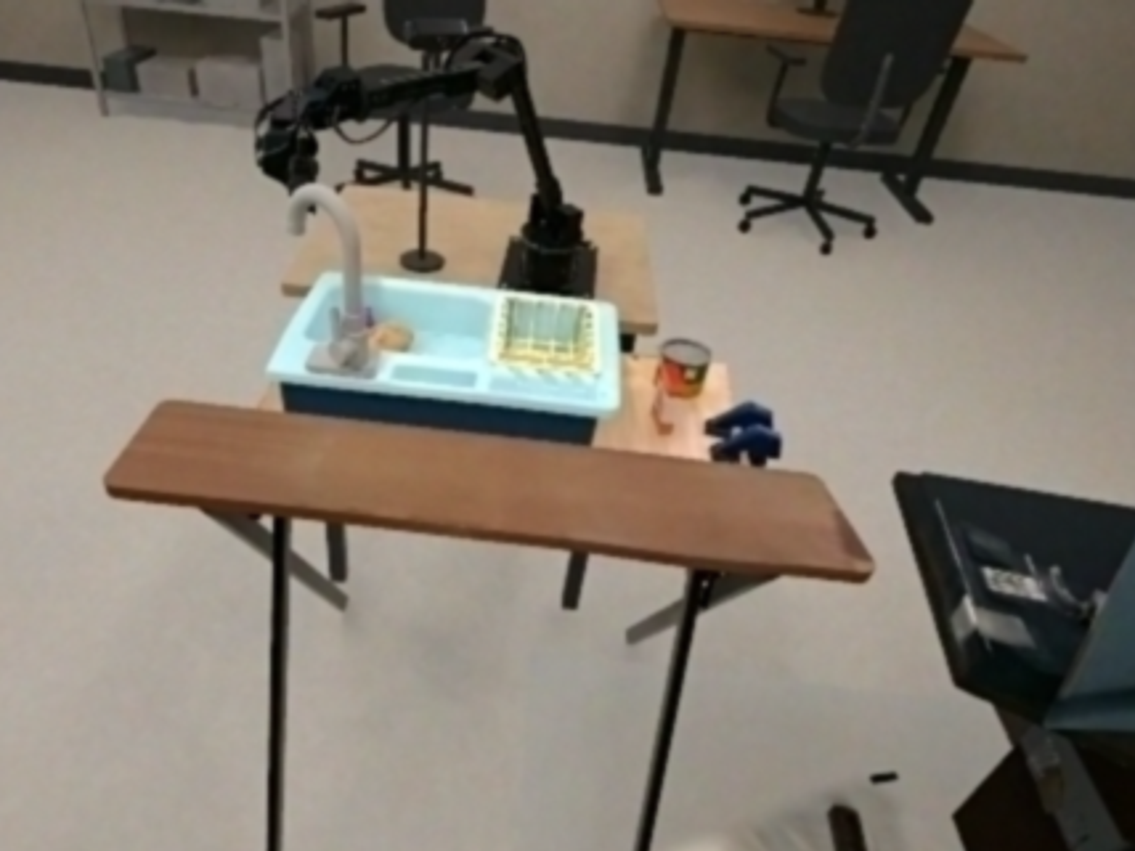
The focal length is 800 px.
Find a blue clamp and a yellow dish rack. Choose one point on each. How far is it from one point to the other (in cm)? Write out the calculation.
Blue clamp: pixel (741, 441), depth ≈ 91.6 cm
Yellow dish rack: pixel (507, 361), depth ≈ 89.1 cm
Offset across the image ≈ 28.3 cm
Depth offset = 91.6 - 89.1 = 2.5 cm
Distance = √(offset across the image² + depth offset²) = √(28.3² + 2.5²) = 28.4 cm
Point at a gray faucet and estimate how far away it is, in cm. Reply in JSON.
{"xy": [354, 314], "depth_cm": 81.6}
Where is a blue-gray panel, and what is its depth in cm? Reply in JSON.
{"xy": [1123, 656], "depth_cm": 75.4}
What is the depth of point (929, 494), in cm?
99.6
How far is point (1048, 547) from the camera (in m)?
0.935
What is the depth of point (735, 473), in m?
0.754
